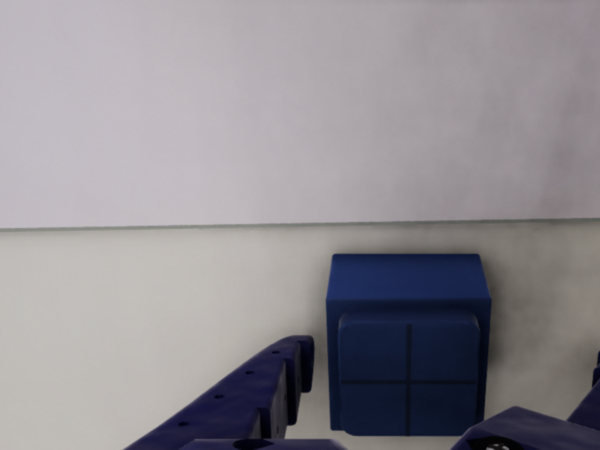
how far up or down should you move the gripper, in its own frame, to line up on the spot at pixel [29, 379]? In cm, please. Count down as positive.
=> 1.3
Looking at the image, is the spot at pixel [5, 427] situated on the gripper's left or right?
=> left
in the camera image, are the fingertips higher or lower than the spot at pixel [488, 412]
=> higher
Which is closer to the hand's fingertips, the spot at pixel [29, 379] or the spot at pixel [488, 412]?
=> spot at pixel [488, 412]
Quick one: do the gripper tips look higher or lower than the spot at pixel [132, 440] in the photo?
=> higher
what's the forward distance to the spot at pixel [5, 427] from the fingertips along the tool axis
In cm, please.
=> 0.9
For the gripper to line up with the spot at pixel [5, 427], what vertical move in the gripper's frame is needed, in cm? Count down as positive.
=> 2.6
